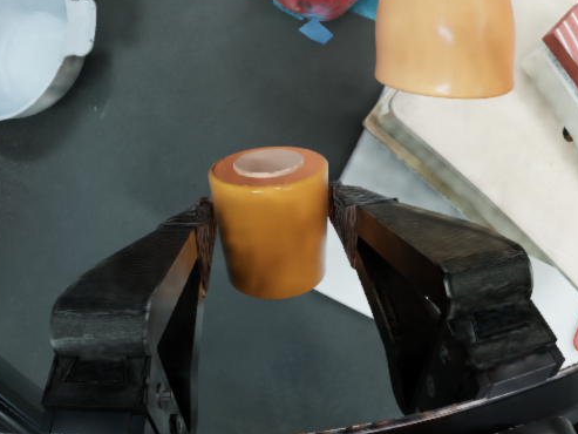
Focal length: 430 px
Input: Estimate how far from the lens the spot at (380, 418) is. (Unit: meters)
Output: I'd estimate 0.311 meters.
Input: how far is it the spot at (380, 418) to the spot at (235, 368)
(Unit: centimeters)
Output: That's roughly 12.0 centimeters.
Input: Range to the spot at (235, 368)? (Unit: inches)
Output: Roughly 12.3 inches.
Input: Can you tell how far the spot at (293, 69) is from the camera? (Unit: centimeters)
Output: Somewhere near 27.9 centimeters.
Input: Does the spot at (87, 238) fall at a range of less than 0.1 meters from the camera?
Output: No.
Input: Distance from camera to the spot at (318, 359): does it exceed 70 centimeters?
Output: No.
